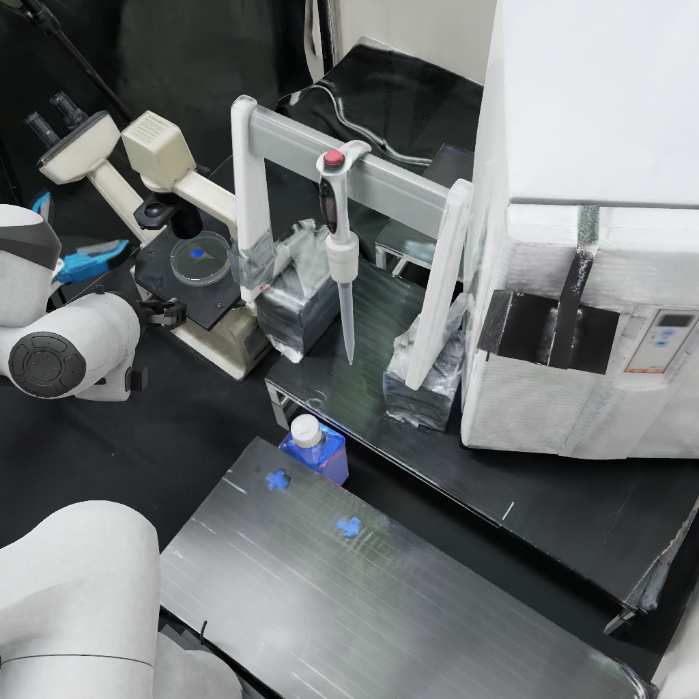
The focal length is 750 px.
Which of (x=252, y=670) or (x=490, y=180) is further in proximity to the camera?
(x=252, y=670)

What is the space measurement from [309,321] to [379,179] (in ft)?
1.02

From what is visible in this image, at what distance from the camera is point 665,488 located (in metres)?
0.98

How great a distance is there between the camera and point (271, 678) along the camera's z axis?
2.907ft

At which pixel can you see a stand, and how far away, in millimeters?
(297, 282), 1047 millimeters

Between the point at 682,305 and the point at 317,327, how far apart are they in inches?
21.65

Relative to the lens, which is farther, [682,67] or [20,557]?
[682,67]

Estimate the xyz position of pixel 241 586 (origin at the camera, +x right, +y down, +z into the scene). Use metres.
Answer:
(-0.134, 0.296, 0.944)

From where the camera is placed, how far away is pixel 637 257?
619 mm

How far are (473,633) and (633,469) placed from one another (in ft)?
1.01

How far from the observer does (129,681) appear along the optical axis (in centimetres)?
54.2

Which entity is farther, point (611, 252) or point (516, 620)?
point (516, 620)

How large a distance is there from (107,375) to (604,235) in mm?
580

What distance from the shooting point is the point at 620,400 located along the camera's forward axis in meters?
0.82

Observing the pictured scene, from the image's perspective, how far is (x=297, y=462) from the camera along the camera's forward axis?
1027 millimetres

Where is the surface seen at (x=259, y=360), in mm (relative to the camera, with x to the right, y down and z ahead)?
(-154, 19, 1291)

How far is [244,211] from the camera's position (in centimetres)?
92.8

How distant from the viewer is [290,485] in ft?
3.31
